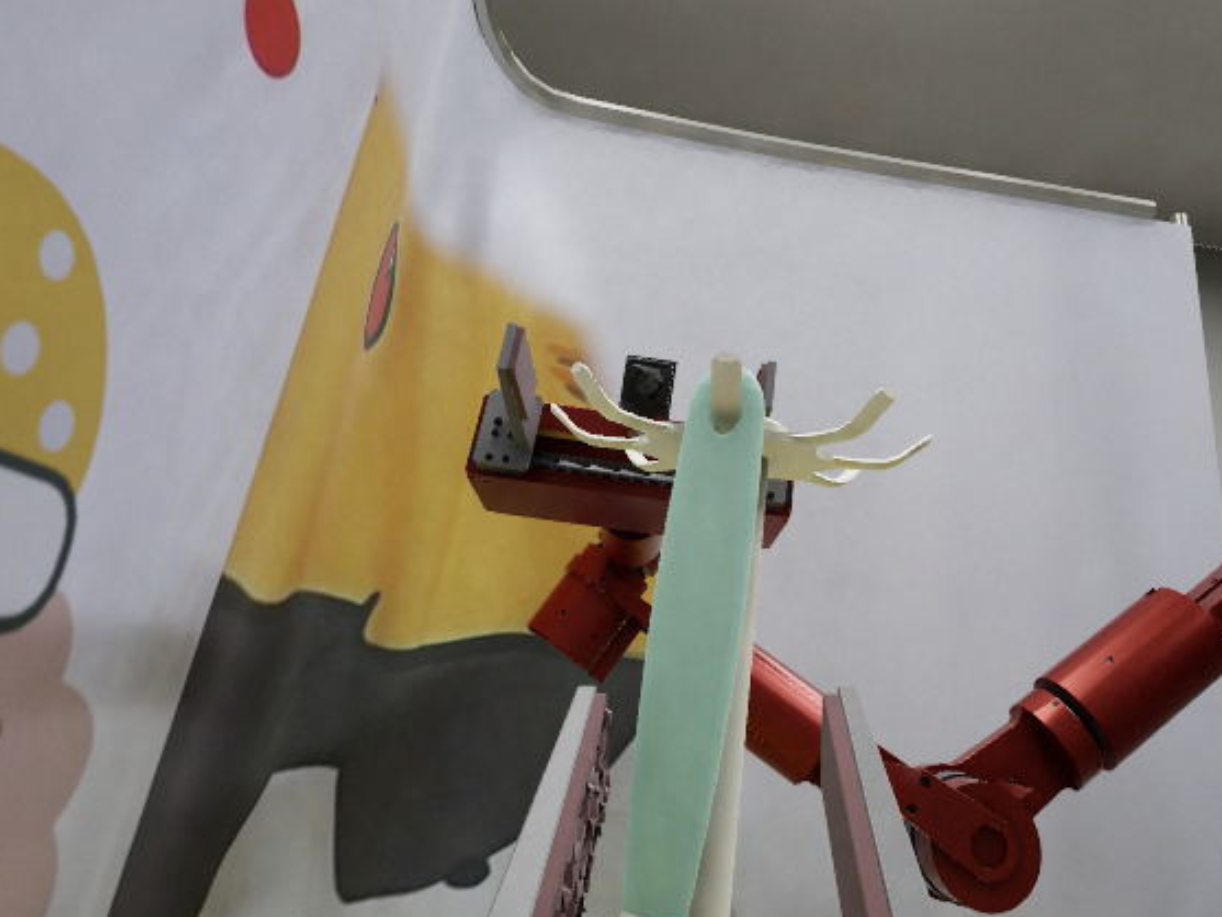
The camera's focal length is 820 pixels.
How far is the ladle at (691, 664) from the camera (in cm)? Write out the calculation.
Real span: about 1.9 cm
Endpoints: (645, 658), (734, 671)
Span in pixels = sqrt((734 - 645)^2 + (671 - 658)^2) = 90 px
Depth = focal length * real span / span in pixels = 820 * 1.9 / 90 = 17.3 cm
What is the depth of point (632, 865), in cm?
16.3
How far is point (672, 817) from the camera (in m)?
0.164
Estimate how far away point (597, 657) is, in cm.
56.0
